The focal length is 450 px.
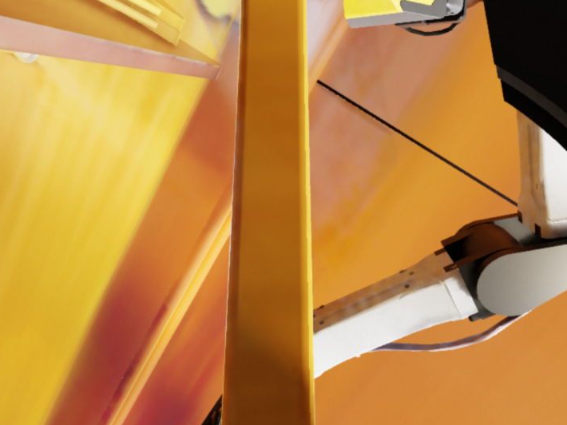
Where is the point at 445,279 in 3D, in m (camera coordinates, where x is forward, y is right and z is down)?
(0.420, 0.152, 0.063)

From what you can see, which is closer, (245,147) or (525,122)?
(245,147)

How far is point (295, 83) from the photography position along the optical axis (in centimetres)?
9.2

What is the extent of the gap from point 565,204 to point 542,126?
445 mm

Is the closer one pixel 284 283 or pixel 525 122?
pixel 284 283

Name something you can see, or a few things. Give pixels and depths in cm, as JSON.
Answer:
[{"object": "brown wooden hanger", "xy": [253, 389], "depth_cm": 6.9}]

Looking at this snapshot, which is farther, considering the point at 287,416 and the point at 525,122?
the point at 525,122

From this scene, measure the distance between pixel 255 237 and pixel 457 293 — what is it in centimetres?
38.8

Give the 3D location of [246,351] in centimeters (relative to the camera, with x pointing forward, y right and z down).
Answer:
(7.1, -0.6, 2.2)

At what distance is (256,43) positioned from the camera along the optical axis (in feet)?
0.314

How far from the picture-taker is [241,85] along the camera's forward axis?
92 millimetres

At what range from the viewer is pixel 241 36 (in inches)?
3.81

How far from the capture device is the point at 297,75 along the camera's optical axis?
9.3 centimetres

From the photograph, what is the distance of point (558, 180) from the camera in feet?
1.278

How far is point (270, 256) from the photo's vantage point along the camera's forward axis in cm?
7.8

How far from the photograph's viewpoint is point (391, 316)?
44.3 centimetres
